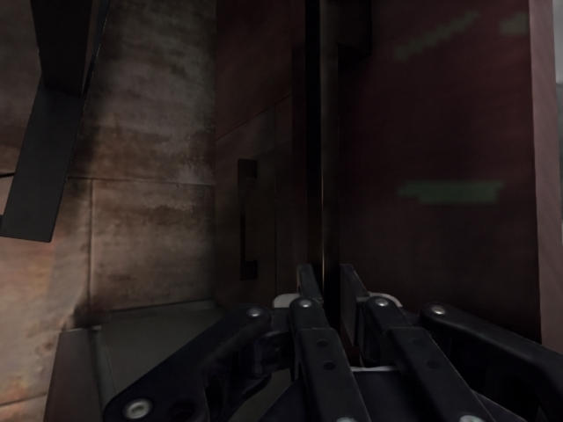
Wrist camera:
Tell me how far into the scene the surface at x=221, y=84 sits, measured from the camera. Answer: About 80.3 cm
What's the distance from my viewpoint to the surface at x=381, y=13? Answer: About 17.5 cm
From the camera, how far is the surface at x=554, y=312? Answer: About 11.8 cm
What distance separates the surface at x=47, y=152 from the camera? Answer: About 61.5 cm
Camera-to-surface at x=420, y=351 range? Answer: About 9.0 cm
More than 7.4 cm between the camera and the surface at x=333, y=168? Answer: Yes
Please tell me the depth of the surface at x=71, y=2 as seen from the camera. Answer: About 37.2 cm
